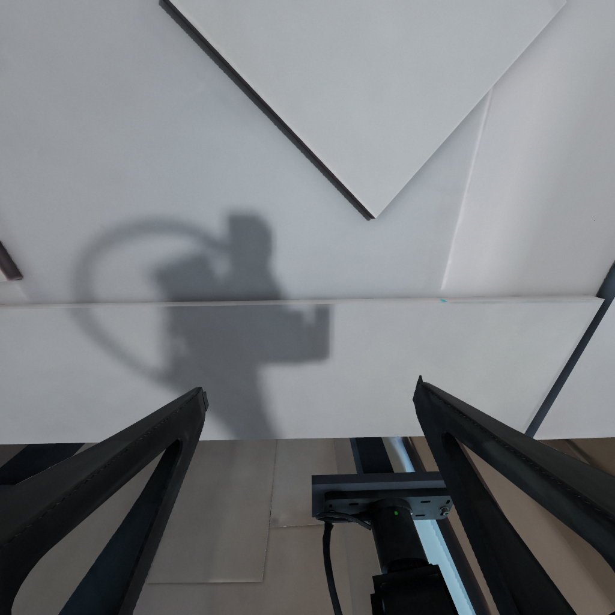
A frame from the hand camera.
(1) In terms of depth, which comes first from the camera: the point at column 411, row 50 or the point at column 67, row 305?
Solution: point at column 411, row 50
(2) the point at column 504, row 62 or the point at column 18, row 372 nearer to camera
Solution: point at column 504, row 62
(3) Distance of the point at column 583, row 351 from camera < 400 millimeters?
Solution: yes
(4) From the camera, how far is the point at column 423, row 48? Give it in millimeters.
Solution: 136
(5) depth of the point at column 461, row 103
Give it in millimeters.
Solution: 147
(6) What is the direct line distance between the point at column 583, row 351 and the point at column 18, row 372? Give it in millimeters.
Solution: 640
